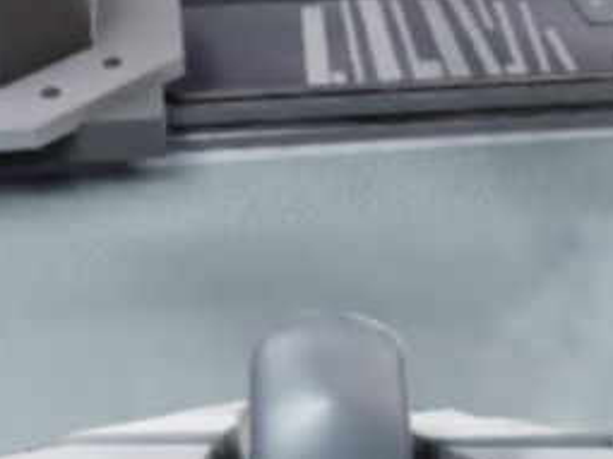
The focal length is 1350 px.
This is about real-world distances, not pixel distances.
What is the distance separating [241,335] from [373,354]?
14.66 inches

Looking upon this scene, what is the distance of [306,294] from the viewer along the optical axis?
0.494 m

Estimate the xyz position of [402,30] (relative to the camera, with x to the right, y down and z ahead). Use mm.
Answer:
(50, -104, 703)

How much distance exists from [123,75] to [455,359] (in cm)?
19.4

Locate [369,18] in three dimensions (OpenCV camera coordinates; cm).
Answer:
(3.3, -11.2, 71.7)

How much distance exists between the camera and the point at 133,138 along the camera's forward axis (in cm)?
54.5

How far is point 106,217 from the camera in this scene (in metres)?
0.540

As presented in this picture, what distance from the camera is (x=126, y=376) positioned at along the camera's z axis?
452 millimetres

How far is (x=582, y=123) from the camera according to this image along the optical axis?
0.607 meters

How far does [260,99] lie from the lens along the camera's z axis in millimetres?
598

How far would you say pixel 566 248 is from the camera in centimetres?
52.1

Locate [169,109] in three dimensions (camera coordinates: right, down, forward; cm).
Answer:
(-5.9, -5.2, 58.1)

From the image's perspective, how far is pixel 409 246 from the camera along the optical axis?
1.712ft

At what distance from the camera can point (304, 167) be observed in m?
0.576
